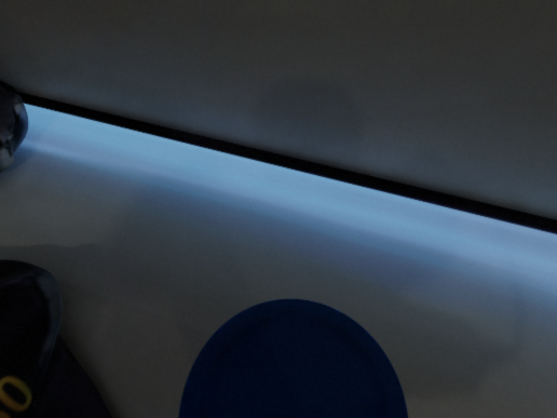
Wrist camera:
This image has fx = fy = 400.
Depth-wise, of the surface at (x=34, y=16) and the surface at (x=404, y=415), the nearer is the surface at (x=404, y=415).
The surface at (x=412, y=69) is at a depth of 0.324 m.
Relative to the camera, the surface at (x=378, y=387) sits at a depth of 0.149 m.
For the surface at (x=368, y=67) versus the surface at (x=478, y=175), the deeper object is the surface at (x=478, y=175).
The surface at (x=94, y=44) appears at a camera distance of 0.416 m.
